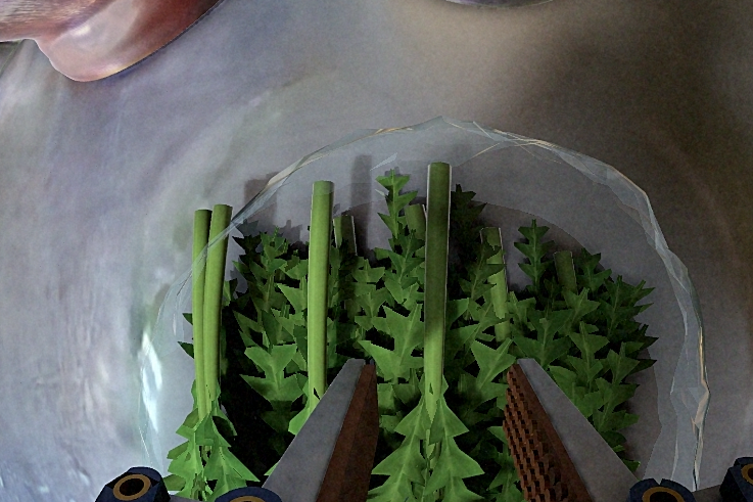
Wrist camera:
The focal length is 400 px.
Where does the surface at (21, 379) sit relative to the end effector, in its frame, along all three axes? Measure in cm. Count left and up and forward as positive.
27.6, -4.1, 5.5
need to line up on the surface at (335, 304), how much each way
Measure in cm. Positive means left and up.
4.1, 1.0
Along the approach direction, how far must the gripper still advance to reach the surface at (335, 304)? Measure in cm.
6.3
